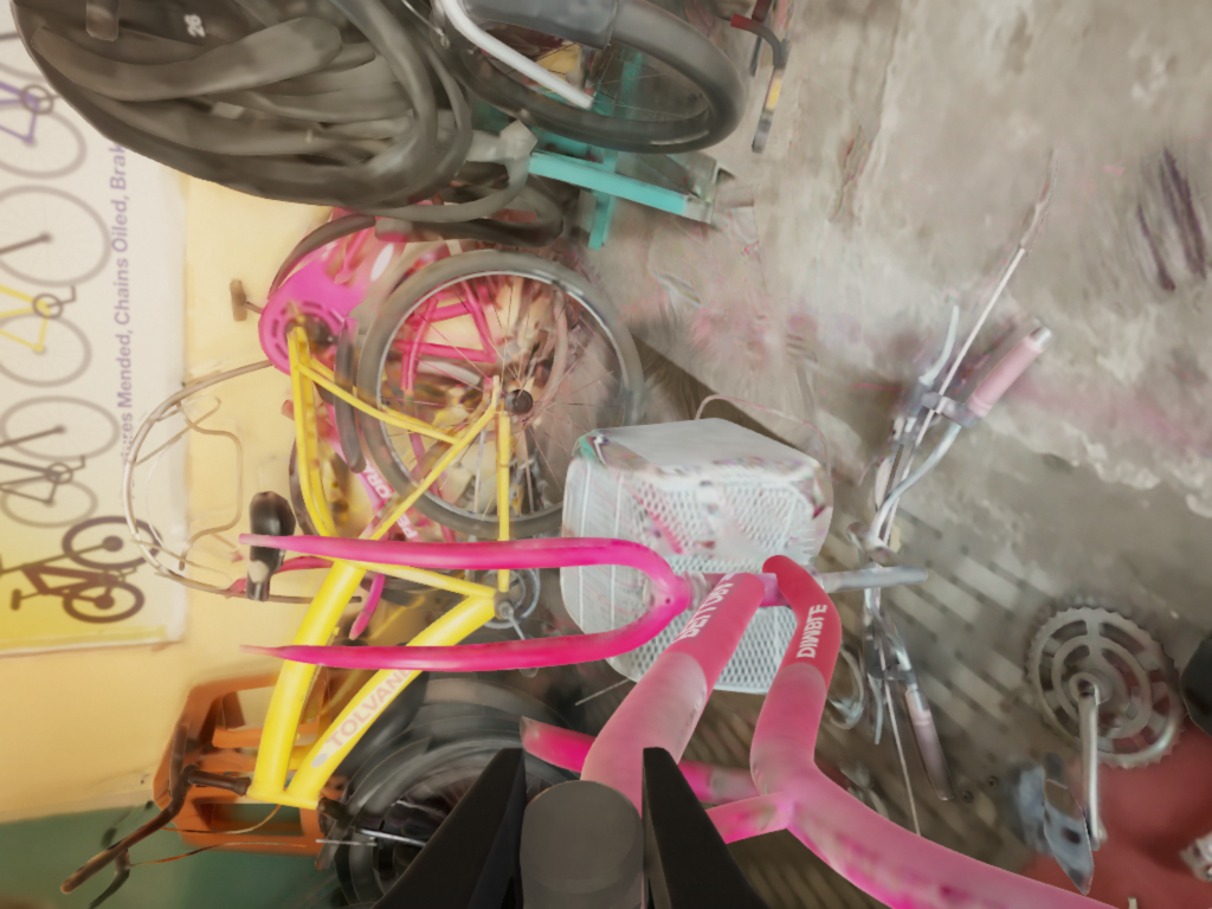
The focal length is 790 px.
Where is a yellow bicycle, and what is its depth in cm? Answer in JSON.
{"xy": [378, 413], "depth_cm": 141.6}
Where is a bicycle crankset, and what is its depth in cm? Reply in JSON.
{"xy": [1097, 682], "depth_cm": 70.8}
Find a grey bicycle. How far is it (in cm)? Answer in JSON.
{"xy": [701, 59], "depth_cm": 102.3}
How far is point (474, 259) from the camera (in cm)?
148.2
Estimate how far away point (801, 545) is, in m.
0.793
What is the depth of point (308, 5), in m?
1.184
